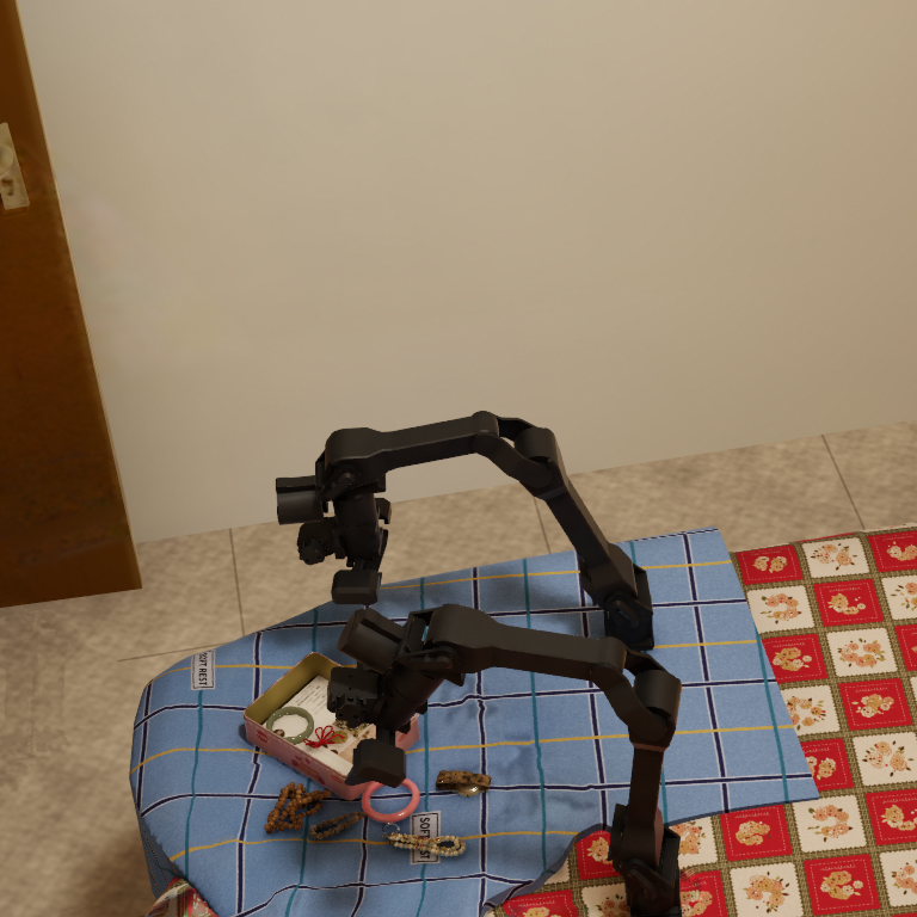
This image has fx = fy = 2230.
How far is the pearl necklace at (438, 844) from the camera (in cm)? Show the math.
True span ≈ 9.9 cm
Opposite edges: (391, 843), (465, 846)
Apparent span = sqrt((465 - 391)^2 + (846 - 843)^2) = 74 px
Distance from the camera = focal length * true span / apparent span = 2230 * 9.9 / 74 = 298.3 cm
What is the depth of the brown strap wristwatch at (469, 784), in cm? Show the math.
True span ≈ 7.2 cm
Opposite edges: (437, 778), (489, 788)
Apparent span = sqrt((489 - 437)^2 + (788 - 778)^2) = 53 px
Distance from the camera = focal length * true span / apparent span = 2230 * 7.2 / 53 = 302.9 cm
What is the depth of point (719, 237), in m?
4.135
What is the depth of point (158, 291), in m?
4.009
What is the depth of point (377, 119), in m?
3.852
